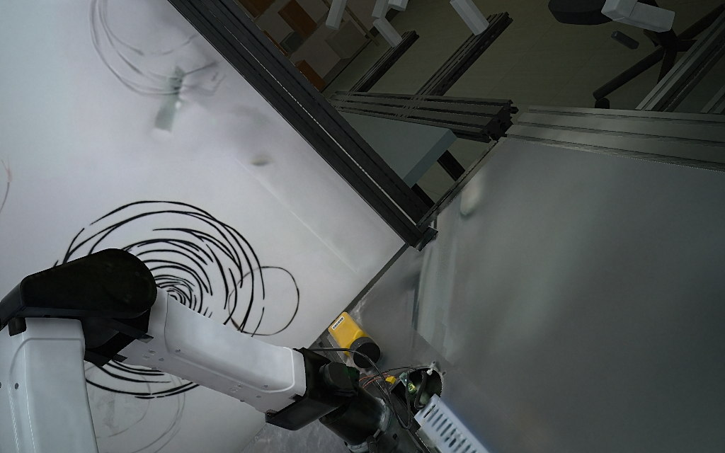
Q1. How far away from the viewer does the yellow bottle located at (343, 333) sit in centimetres? Don't use digits.
A1. Ninety-one centimetres

Q2. ok so point (353, 359) and point (387, 106), which one is further away from the camera in this shot
A2. Point (387, 106)

Q3. Check whether the distance from the camera to point (341, 110) is below 460 centimetres.
A3. Yes

Q4. Estimate the camera's range to point (549, 381). (Unit: centimetres) Don't use digits.
A4. Sixty-three centimetres

Q5. What's the z-distance of point (30, 442) from the camera in centimetres? Don't use digits.
A5. Forty-one centimetres

